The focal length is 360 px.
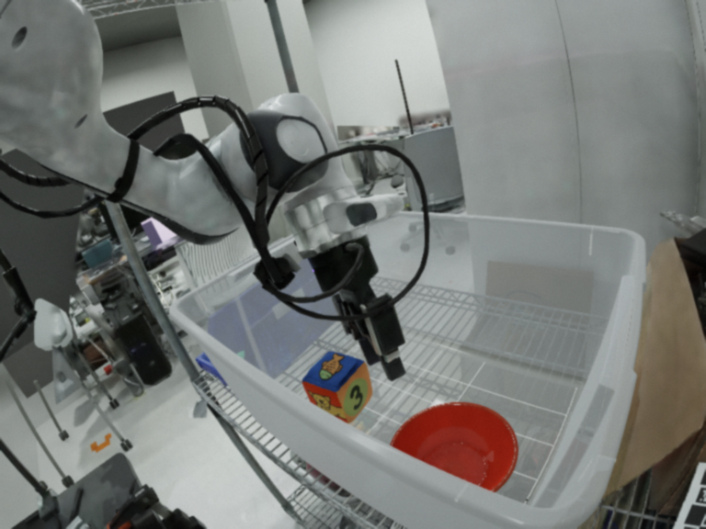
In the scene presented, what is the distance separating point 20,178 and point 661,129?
1389 millimetres

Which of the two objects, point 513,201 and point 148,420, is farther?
point 148,420

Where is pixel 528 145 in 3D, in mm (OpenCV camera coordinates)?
(608, -414, 1089)

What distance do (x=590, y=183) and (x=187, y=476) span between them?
1936 mm

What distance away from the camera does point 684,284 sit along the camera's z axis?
0.299m

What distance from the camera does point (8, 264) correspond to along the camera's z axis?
0.356m

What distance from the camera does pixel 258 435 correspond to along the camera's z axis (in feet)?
4.647

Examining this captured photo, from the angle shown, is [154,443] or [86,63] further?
[154,443]

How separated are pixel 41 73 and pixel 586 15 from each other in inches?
48.72

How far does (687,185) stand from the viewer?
28.74 inches

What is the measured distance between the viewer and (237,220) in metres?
0.341

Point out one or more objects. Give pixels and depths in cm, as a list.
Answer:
- colourful toy cube (324,388): 50.3 cm

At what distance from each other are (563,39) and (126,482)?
151.9 centimetres

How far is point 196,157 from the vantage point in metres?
0.316

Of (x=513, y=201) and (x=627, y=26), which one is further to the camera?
(x=513, y=201)

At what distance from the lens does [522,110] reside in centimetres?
104.1

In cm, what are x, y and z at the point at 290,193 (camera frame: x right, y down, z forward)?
(-5.6, -6.5, 31.6)

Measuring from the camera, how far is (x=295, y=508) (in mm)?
1055
